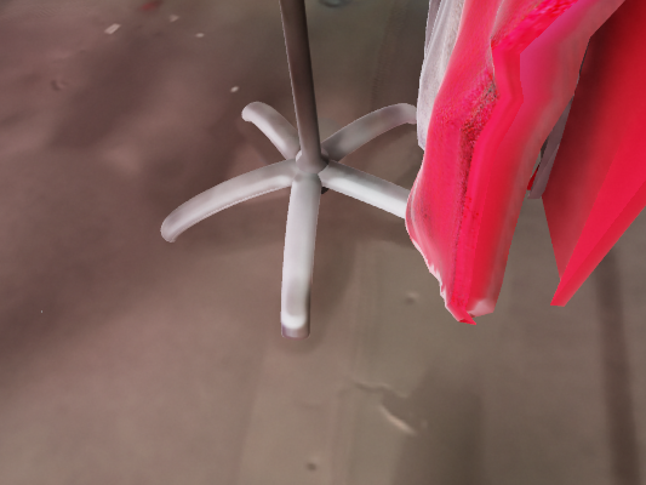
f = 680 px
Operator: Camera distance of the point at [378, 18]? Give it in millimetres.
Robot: about 1201 millimetres
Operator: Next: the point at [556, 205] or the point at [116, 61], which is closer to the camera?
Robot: the point at [556, 205]
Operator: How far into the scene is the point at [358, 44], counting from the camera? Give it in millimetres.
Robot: about 1164 millimetres
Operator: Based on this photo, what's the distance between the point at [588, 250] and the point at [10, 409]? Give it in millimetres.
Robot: about 745 millimetres
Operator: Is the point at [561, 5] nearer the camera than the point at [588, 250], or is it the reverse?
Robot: the point at [561, 5]
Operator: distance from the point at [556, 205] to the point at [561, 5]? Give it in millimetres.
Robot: about 204 millimetres
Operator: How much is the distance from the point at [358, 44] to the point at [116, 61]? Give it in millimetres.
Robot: about 427 millimetres
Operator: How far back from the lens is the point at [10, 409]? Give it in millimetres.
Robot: about 814 millimetres
